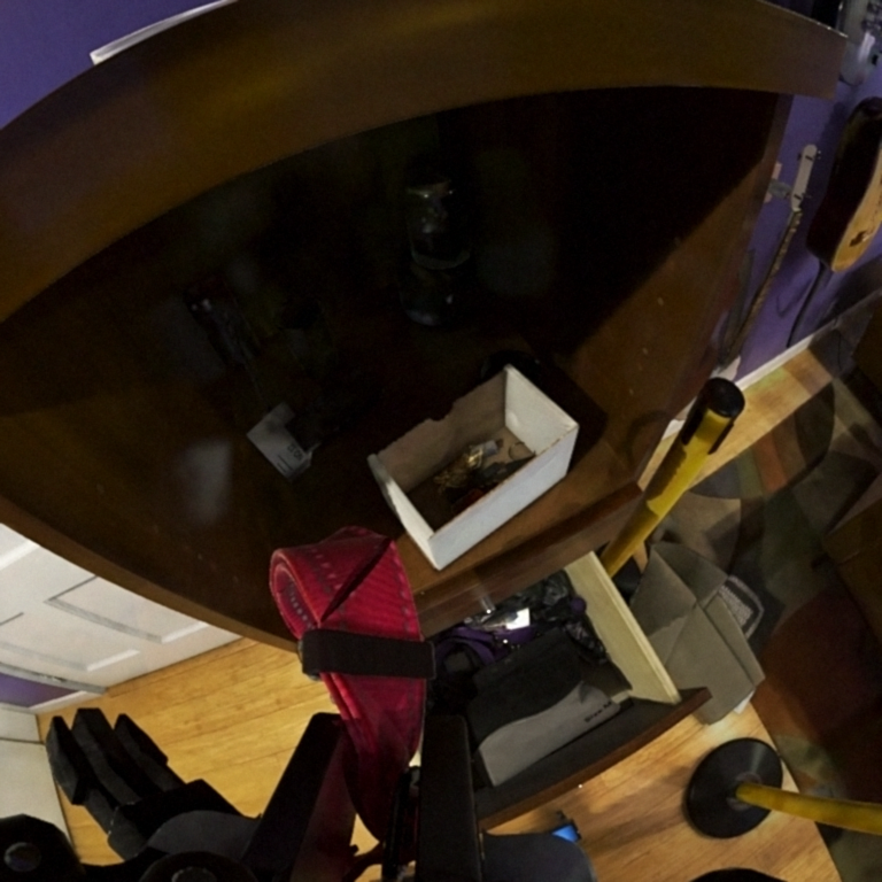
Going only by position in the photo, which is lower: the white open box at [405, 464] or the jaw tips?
the jaw tips
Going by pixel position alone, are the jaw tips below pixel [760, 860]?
nope
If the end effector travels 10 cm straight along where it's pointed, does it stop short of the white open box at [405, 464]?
yep
